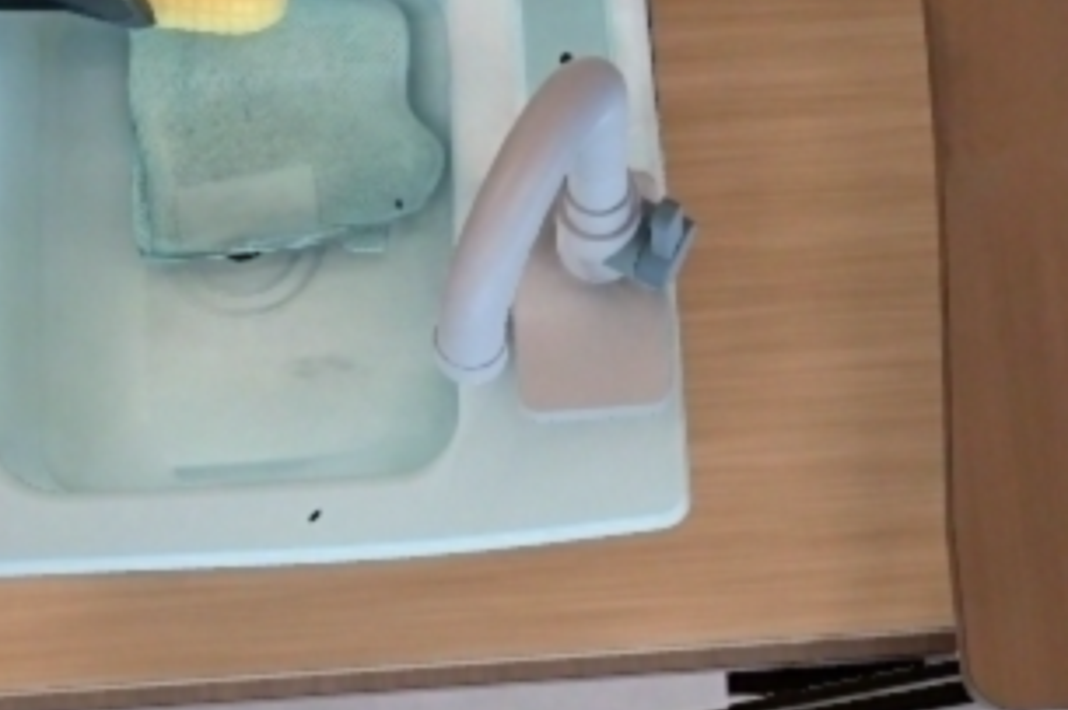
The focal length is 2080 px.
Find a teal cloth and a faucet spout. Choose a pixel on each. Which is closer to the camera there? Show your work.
Teal cloth: at (351, 148), depth ≈ 76.2 cm
Faucet spout: at (586, 113), depth ≈ 52.5 cm
Comparison: 52.5 < 76.2
Closer: faucet spout
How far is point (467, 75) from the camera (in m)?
0.716
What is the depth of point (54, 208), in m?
0.768
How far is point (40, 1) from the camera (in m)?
0.657
